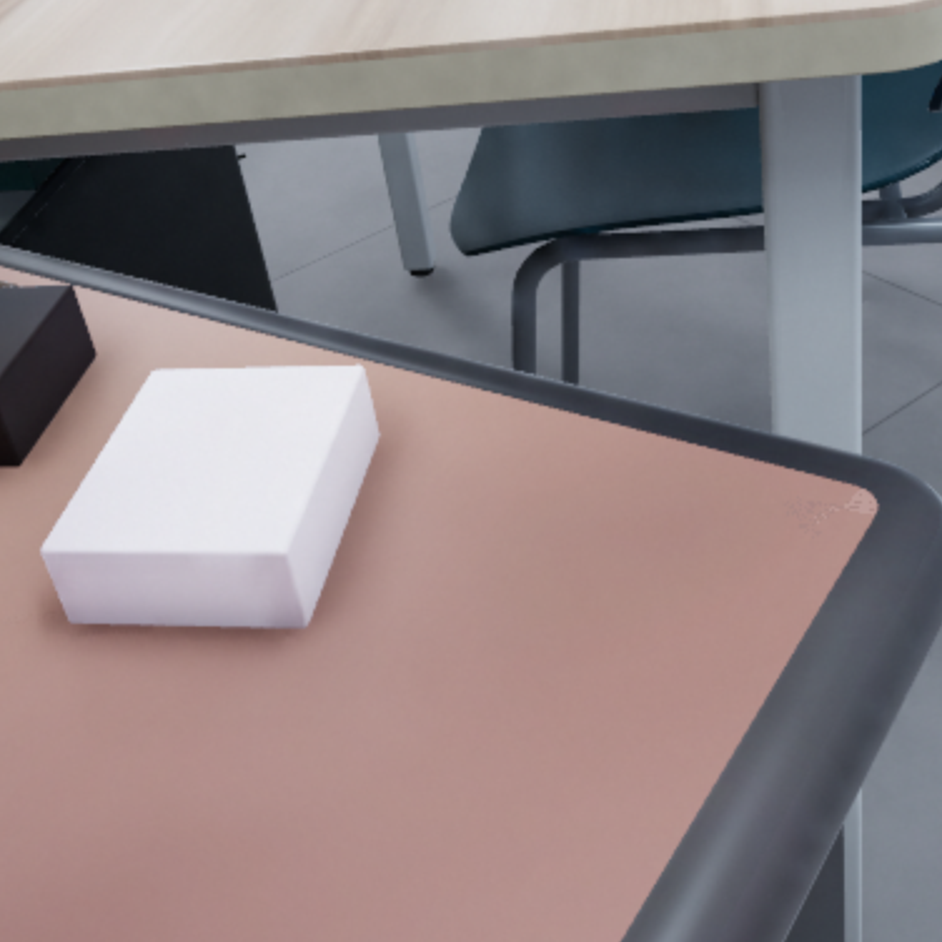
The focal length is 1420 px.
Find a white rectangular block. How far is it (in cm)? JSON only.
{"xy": [261, 447], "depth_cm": 26.1}
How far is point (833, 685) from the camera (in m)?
0.218
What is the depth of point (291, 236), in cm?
205.8
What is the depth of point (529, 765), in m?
0.213
